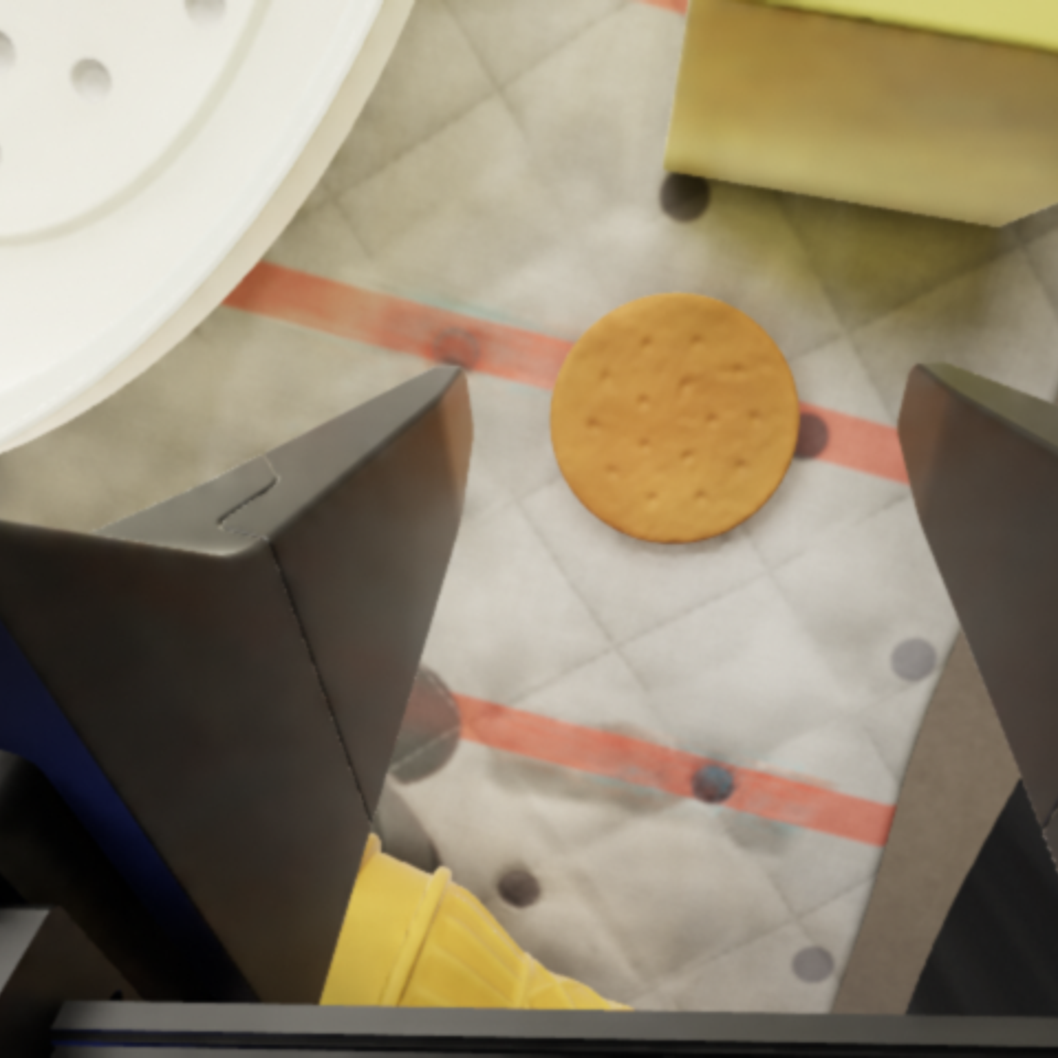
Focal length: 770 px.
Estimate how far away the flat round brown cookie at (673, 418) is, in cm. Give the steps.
Real span ≈ 4.3 cm
Edge pixels: (586, 506), (764, 328)
Span in pixels = sqrt((764 - 586)^2 + (506 - 328)^2) = 252 px
Distance = focal length * real span / span in pixels = 770 * 4.3 / 252 = 13.1 cm
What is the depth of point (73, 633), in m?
0.041
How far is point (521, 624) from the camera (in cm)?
14.8
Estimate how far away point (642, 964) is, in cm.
16.1
